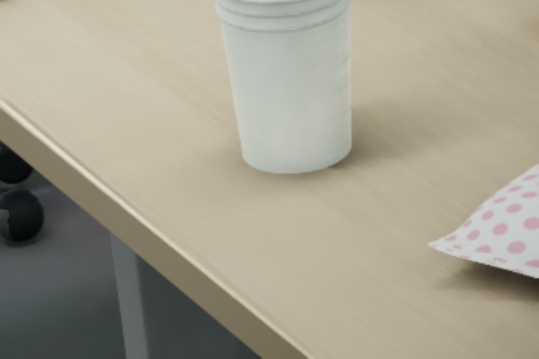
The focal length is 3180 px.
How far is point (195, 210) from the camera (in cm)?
160.7
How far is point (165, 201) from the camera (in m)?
1.62
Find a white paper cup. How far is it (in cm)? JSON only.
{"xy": [309, 38], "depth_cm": 159.7}
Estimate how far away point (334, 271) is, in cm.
152.7
